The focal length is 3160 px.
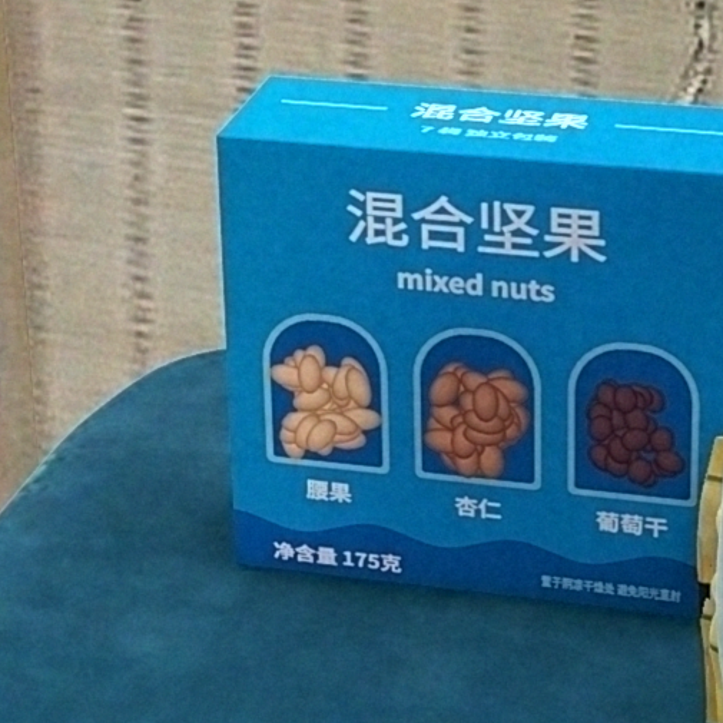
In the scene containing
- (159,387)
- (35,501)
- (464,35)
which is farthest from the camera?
(464,35)

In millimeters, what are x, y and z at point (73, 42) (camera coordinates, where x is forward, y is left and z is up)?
(1584, 145, 160)

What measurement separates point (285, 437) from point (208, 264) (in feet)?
2.25

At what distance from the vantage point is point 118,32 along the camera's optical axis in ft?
5.18

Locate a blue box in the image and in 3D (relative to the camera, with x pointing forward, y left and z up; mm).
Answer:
[508, 282], at (901, -42, 22)

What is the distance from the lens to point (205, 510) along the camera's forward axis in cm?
100.1

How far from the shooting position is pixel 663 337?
2.935 feet

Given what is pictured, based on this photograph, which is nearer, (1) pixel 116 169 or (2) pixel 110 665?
(2) pixel 110 665

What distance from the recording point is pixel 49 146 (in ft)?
5.28

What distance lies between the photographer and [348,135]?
90.3 cm

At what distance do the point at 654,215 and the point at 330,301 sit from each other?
0.333 feet

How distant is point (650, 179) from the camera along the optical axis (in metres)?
0.88

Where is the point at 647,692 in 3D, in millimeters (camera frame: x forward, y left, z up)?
(894, -81, -93)

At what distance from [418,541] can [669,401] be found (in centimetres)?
9.3

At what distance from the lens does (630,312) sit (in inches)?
35.21

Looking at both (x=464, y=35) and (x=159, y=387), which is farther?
(x=464, y=35)

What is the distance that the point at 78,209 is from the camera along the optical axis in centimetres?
162.2

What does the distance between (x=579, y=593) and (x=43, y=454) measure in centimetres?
78.6
